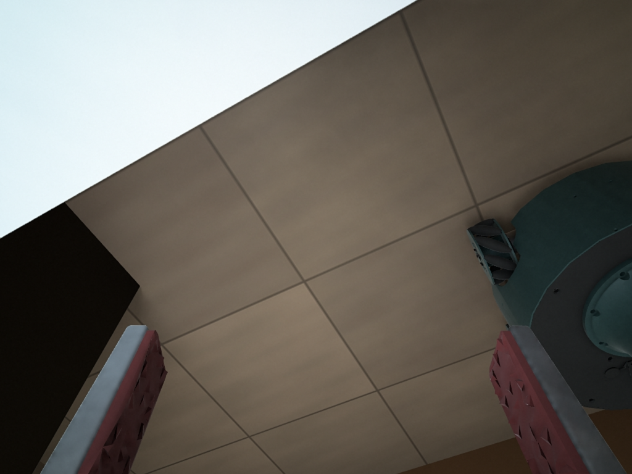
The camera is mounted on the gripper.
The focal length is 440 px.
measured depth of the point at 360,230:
1048 mm
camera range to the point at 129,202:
1011 mm
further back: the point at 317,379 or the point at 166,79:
the point at 317,379
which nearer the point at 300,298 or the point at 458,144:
the point at 458,144
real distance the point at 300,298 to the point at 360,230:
247 mm
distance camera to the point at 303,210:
1022 mm
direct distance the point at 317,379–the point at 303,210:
552 mm
